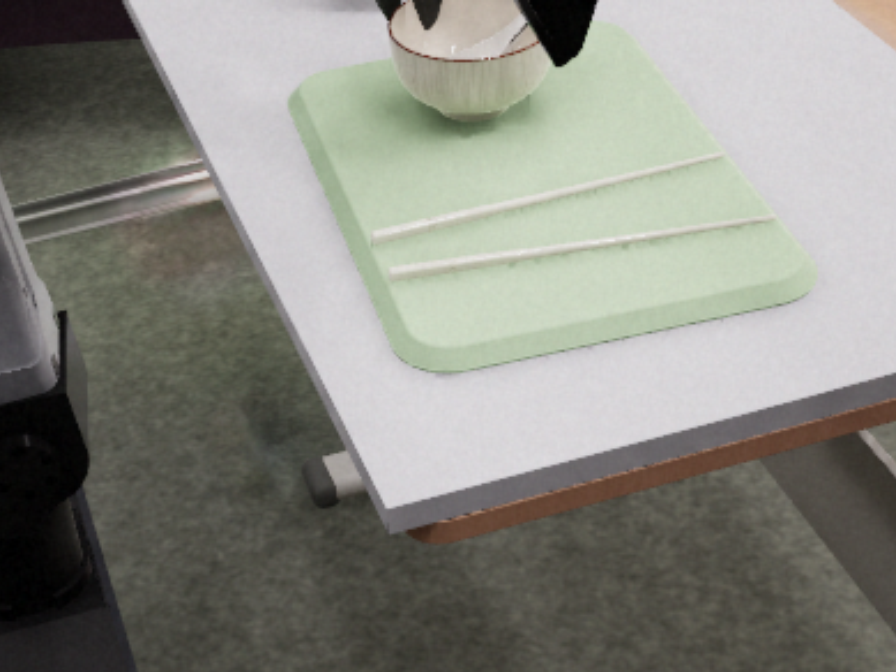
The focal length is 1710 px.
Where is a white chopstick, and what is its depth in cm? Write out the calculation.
Location: (418, 226)
Endpoints: (371, 239), (720, 151)
Apparent size = √((720 − 371)² + (239 − 151)²) = 360 px
Actual size ≈ 24.4 cm
Distance = focal length × actual size / apparent size = 1710 × 24.4 / 360 = 115.9 cm
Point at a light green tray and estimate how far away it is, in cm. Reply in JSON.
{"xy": [620, 125], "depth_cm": 118.0}
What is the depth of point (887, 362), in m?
0.980
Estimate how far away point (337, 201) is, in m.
1.159
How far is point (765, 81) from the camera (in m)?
1.227
